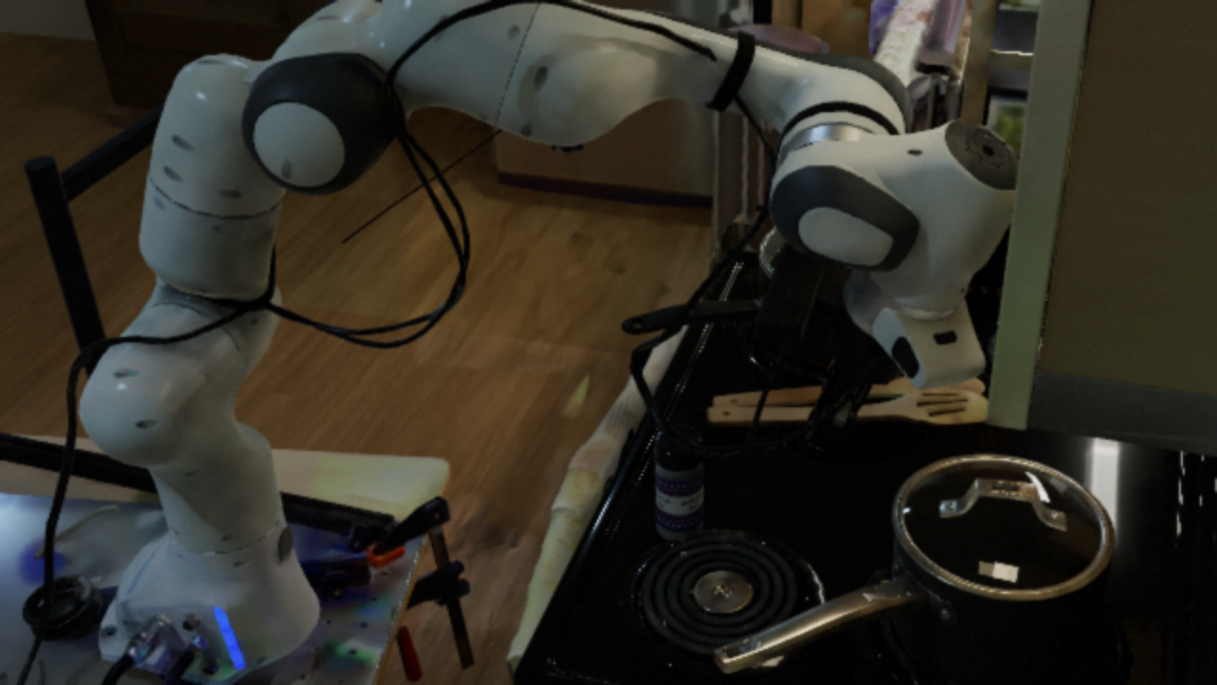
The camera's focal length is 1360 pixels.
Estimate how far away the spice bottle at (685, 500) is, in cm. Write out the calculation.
True size ≈ 4.4 cm
Edge pixels: (656, 500), (703, 500)
Size in pixels = 703 - 656 = 47 px
Depth = focal length * true size / size in pixels = 1360 * 4.4 / 47 = 127.3 cm
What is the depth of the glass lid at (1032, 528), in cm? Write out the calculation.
True size ≈ 17.7 cm
Edge pixels: (893, 528), (1112, 528)
Size in pixels = 1112 - 893 = 219 px
Depth = focal length * true size / size in pixels = 1360 * 17.7 / 219 = 109.9 cm
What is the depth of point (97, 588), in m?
1.49
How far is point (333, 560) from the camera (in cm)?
152.0
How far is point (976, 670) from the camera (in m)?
1.11
